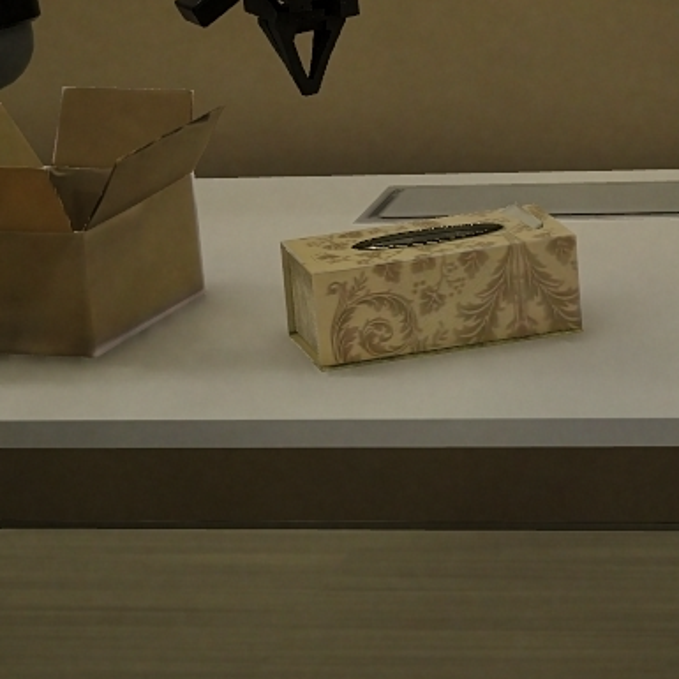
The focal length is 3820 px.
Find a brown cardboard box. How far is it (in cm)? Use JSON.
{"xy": [108, 189], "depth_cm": 325.7}
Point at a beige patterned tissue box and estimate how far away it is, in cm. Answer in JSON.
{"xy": [432, 309], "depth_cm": 323.2}
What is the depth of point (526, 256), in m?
3.246
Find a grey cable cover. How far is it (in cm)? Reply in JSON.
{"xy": [388, 193], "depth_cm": 379.4}
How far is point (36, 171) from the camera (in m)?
3.232
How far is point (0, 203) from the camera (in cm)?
327.4
